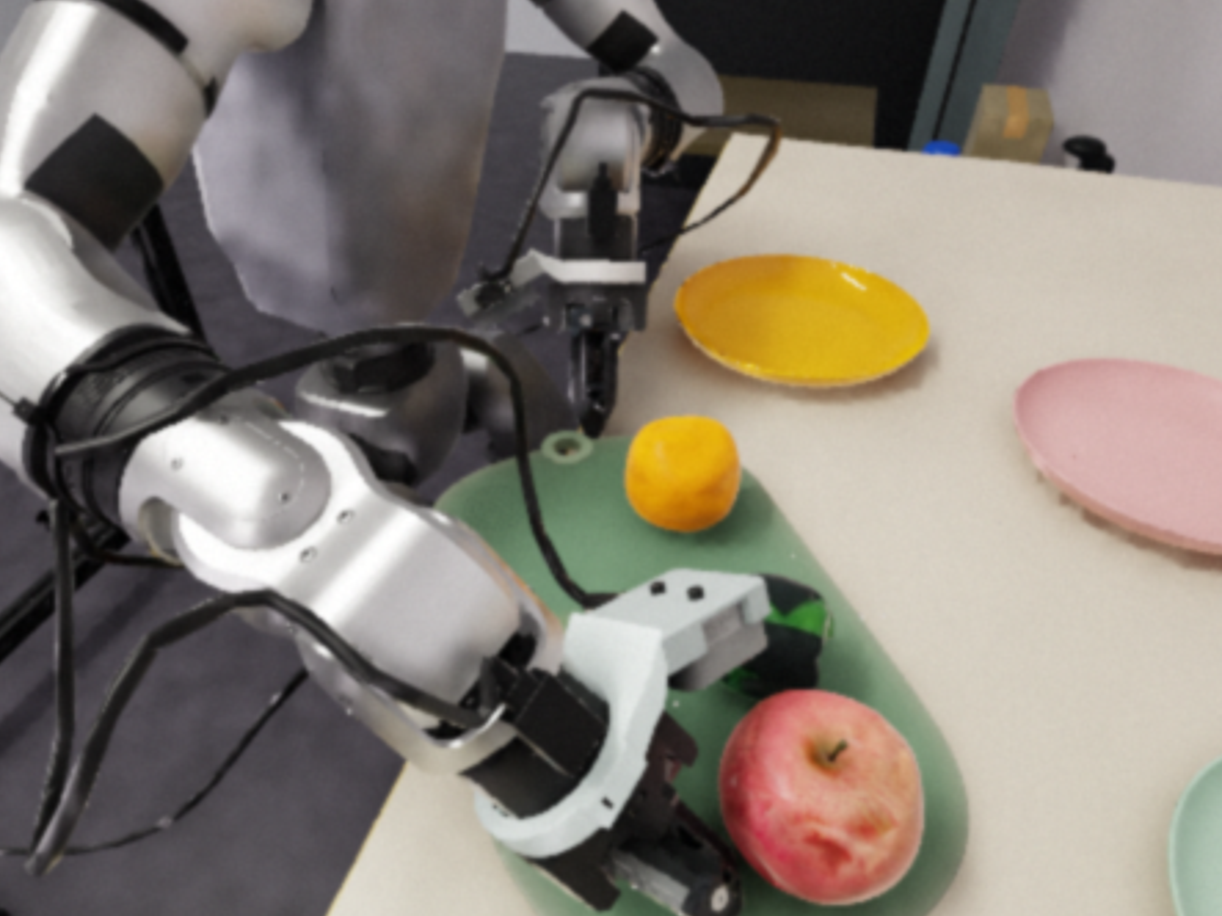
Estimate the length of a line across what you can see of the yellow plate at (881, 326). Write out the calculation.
Physical size ≈ 19.1 cm
Endpoints: (678, 320), (926, 320)
Size in the image = 926 - 678 = 248 px
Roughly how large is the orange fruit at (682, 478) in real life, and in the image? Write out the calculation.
Physical size ≈ 6.3 cm
Endpoints: (682, 416), (682, 531)
Size in the image = 531 - 416 = 115 px
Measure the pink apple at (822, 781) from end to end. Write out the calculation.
Physical size ≈ 7.2 cm
Endpoints: (822, 692), (822, 904)
Size in the image = 904 - 692 = 212 px
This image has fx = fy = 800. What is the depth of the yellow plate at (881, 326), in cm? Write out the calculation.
Depth = focal length · physical size / size in the image = 800 · 19.1 / 248 = 61.6 cm
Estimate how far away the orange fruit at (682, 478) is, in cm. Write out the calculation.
Depth = focal length · physical size / size in the image = 800 · 6.3 / 115 = 43.8 cm
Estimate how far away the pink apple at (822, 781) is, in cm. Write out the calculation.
Depth = focal length · physical size / size in the image = 800 · 7.2 / 212 = 27.2 cm
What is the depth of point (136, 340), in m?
0.244
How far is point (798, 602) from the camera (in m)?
0.350
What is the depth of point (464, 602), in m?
0.209
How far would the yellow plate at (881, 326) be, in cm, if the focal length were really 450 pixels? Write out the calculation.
Depth = focal length · physical size / size in the image = 450 · 19.1 / 248 = 34.7 cm
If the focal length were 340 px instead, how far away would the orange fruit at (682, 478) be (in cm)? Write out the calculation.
Depth = focal length · physical size / size in the image = 340 · 6.3 / 115 = 18.6 cm
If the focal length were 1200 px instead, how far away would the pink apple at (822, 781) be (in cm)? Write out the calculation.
Depth = focal length · physical size / size in the image = 1200 · 7.2 / 212 = 40.8 cm
